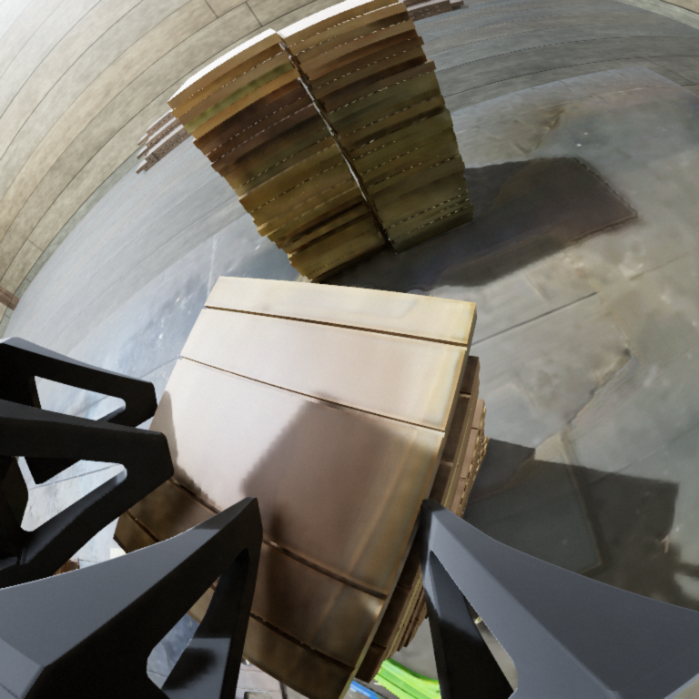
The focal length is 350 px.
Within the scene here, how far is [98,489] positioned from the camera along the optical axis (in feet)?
0.263

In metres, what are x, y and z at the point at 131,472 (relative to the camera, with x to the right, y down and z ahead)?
(-0.064, 0.036, 0.084)

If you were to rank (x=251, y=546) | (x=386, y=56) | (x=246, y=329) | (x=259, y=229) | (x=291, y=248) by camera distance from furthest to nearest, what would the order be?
(x=291, y=248) → (x=259, y=229) → (x=386, y=56) → (x=246, y=329) → (x=251, y=546)

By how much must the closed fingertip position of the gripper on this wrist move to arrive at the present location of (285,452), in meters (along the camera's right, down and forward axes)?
(-0.018, -0.013, 0.019)

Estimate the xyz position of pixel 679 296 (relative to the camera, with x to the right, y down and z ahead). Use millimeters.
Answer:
(371, -60, 264)

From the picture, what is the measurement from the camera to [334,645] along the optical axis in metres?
0.075

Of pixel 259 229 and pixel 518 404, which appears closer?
pixel 518 404

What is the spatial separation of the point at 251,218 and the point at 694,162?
0.840 metres

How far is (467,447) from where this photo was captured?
16.5 cm

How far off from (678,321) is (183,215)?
1.064 meters

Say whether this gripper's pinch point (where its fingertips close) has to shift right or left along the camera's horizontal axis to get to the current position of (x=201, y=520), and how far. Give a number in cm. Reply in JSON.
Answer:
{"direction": "left", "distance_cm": 5.0}

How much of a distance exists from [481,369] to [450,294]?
10.1 cm

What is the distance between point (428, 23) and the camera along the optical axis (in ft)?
3.383

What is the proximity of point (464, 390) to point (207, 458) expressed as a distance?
0.325 feet

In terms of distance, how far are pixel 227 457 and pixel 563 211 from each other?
18.53 inches

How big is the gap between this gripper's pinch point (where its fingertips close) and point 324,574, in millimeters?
19

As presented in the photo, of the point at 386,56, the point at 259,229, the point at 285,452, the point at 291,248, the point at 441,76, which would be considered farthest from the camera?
the point at 441,76

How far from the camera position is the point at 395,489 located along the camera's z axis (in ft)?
0.297

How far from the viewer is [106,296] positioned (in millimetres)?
855

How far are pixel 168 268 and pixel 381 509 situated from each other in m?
0.800

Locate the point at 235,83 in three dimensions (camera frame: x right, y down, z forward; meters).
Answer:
(-0.102, -0.237, 0.235)

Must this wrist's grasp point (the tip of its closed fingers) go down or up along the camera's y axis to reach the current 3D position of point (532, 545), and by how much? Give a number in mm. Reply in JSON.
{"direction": "down", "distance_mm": 125}

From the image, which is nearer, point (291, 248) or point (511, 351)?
point (511, 351)

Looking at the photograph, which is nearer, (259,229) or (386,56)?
(386,56)

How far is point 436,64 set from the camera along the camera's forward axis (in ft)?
2.412

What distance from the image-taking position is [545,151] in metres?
0.432

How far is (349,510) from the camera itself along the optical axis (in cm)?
9.2
